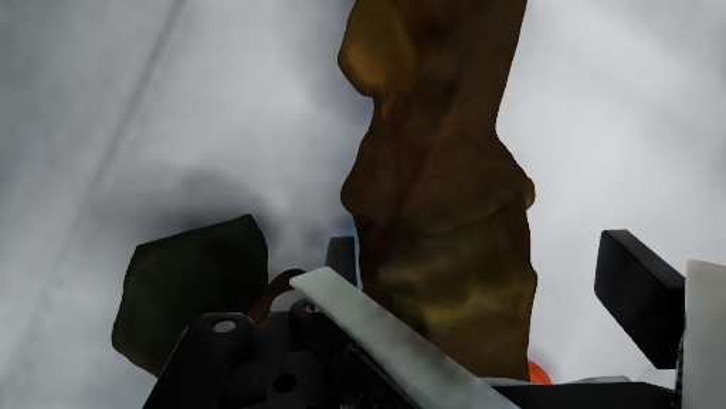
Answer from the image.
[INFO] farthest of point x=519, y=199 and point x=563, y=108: point x=563, y=108
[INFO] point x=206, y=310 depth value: 18.8 centimeters
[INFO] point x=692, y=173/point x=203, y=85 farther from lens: point x=692, y=173
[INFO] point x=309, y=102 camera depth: 19.1 centimeters
